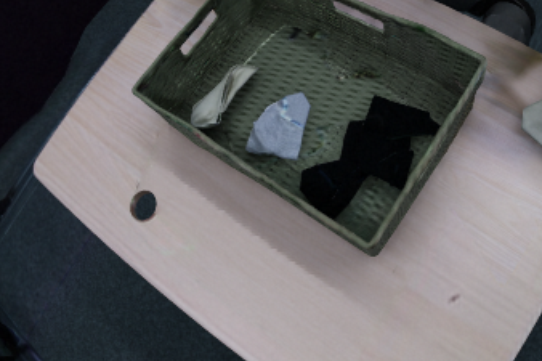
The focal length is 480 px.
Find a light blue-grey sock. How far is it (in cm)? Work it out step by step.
Pixel: (278, 117)
Opposite edges: (258, 118), (304, 130)
Size in the image = √((304 - 258)² + (130 - 118)²) = 48 px
True size ≈ 6.8 cm
Depth = focal length × true size / size in the image = 480 × 6.8 / 48 = 68.0 cm
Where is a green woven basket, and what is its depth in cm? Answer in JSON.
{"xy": [345, 66], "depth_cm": 68.7}
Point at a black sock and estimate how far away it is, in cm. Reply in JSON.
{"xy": [385, 121], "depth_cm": 62.9}
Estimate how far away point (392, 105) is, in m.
0.640
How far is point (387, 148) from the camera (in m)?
0.609
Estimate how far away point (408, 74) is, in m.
0.660
